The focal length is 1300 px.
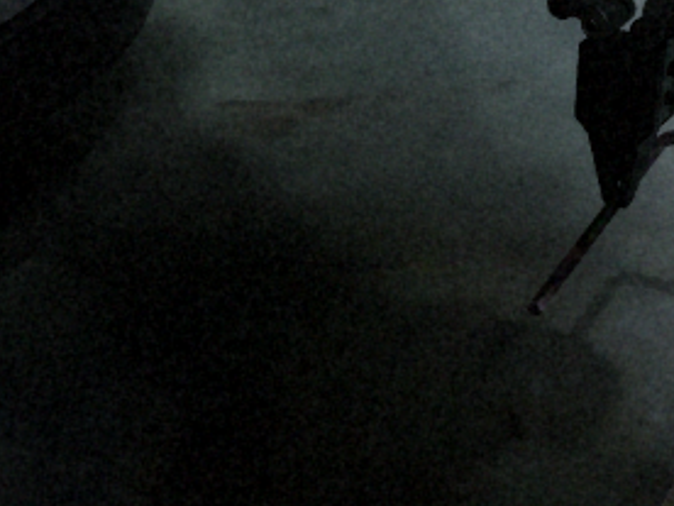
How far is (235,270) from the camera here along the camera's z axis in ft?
1.75

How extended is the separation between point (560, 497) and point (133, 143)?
29.5 cm

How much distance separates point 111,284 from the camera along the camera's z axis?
539 millimetres

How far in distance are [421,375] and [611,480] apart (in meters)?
0.08

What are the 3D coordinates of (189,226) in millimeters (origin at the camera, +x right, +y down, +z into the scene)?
(-63, -12, 564)

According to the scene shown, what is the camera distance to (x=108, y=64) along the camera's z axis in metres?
0.56

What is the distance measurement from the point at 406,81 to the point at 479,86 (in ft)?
0.12

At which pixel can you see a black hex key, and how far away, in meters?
(614, 201), 0.448 meters

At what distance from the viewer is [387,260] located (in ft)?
1.73

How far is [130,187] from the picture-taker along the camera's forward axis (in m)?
0.59

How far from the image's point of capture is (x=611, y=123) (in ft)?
1.43

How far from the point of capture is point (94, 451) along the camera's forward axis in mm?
465

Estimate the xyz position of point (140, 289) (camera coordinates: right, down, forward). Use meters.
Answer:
(-0.080, 0.015, 0.533)

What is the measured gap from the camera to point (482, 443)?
0.44 metres
